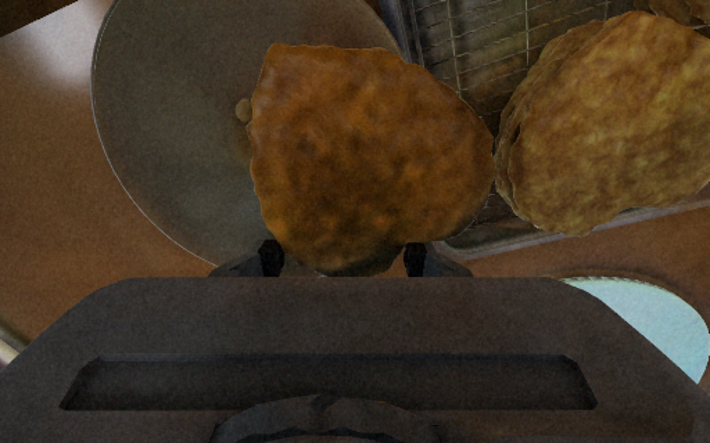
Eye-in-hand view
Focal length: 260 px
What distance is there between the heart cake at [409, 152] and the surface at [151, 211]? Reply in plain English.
approx 20.2 centimetres
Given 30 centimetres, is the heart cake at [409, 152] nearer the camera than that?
yes
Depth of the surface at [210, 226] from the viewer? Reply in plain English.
Roughly 22.6 centimetres from the viewpoint.
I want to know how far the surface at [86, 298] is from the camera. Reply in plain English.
Depth: 10.1 centimetres.
